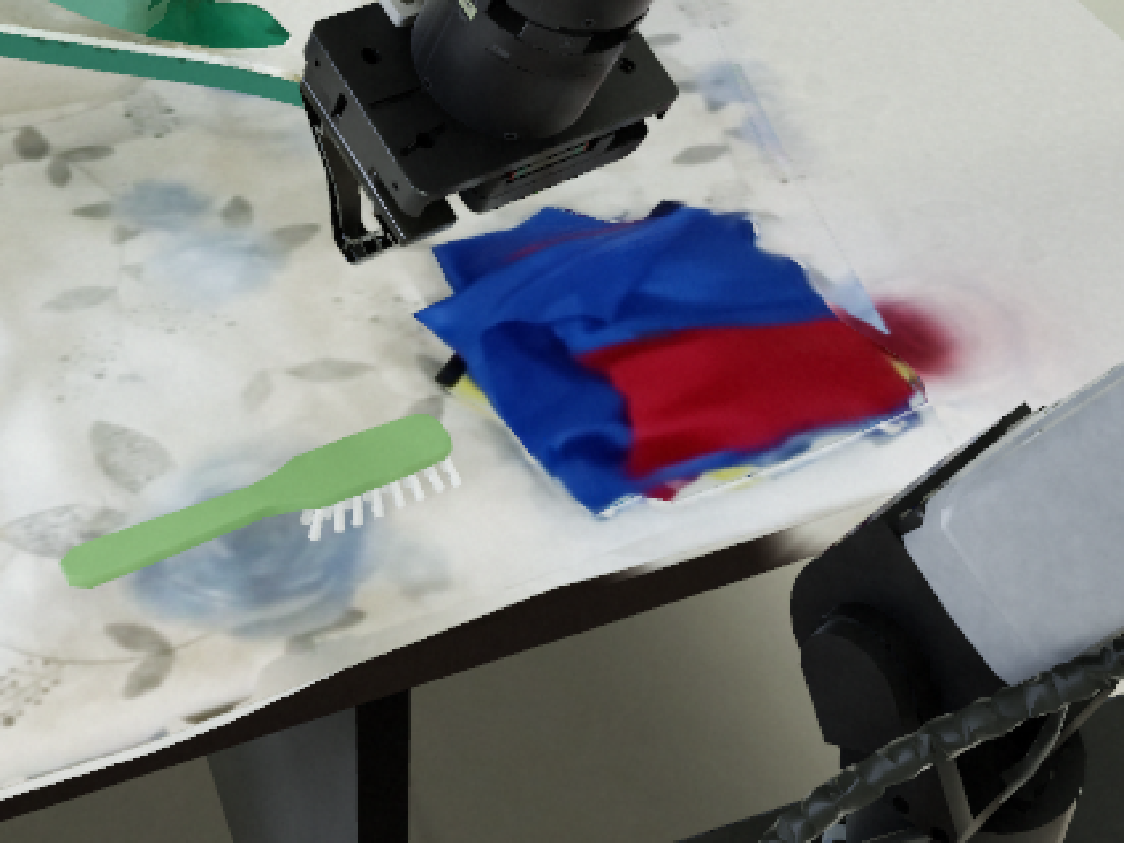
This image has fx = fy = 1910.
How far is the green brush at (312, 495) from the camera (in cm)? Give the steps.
Real size ~ 14.2 cm
Edges: (73, 585), (452, 443)
Size in the image = sqrt((452 - 73)**2 + (585 - 443)**2) = 405 px
Distance from the camera = focal length * real size / size in the image = 1910 * 14.2 / 405 = 67.0 cm
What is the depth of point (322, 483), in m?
0.686
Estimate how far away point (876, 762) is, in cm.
46.8
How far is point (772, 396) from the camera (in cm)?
76.0
